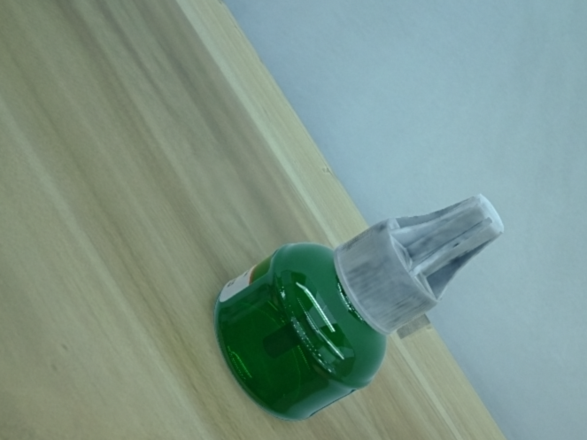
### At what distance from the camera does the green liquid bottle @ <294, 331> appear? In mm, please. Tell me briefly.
Estimated at 203 millimeters.

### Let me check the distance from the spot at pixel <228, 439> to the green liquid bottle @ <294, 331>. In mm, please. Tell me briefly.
About 31 millimeters.

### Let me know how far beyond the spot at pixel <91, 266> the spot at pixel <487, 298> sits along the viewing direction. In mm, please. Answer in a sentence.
The gap is 178 millimeters.

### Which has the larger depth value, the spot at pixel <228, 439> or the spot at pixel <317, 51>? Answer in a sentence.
The spot at pixel <317, 51> is more distant.

